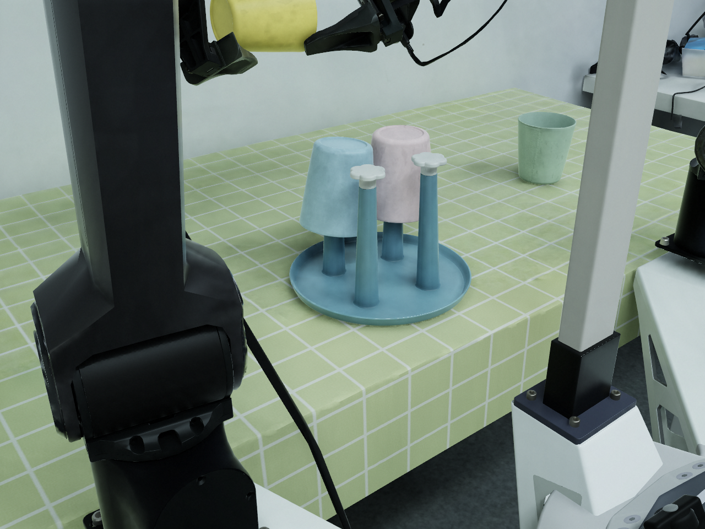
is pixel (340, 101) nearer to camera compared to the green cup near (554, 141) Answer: no
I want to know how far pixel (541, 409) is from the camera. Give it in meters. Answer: around 0.528 m
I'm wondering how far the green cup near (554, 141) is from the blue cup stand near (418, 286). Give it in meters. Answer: around 0.342 m
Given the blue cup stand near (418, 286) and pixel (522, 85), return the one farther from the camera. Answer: pixel (522, 85)
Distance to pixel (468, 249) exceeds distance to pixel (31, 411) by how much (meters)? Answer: around 0.245 m
